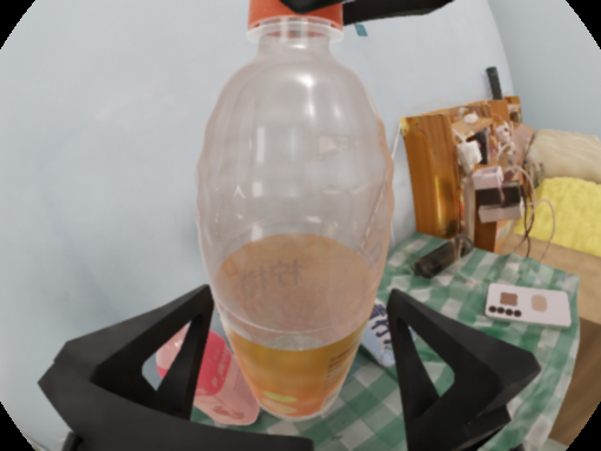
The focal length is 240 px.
Checking the small pale box at (x=484, y=181) against the tall dark cylinder at (x=497, y=94), the farther from the camera turns out to be the tall dark cylinder.
Checking the clear bottle at (x=278, y=289) against the black cylinder at (x=434, y=268), the farther from the camera turns out to be the black cylinder.
Checking the black rectangular box at (x=499, y=194) against the white rectangular slab at (x=551, y=304), the farther from the camera turns out to be the black rectangular box.
